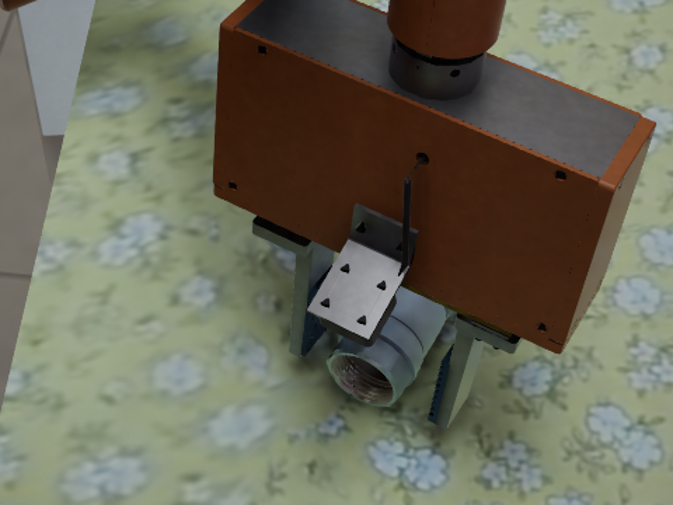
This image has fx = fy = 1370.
Give me the range from the camera to the surface at (581, 334). Give it in metres. -> 0.665 meters.
If I drew a straight line from the surface at (655, 373) to the surface at (638, 59), how long would it be? Give it in metres. -> 0.214 meters.
Is the surface at (638, 59) less than 0.4 meters out from the lens? -> No.
how far away is the surface at (439, 225) from the camera in this shot
Give it in metres. -> 0.514 meters.
If I'm looking through this camera, how far away is the surface at (655, 373)? Give it in metres. -> 0.652 meters.
Estimate the distance that separates the surface at (318, 334) and the surface at (46, 261). Give it in metres. -> 0.151 meters.
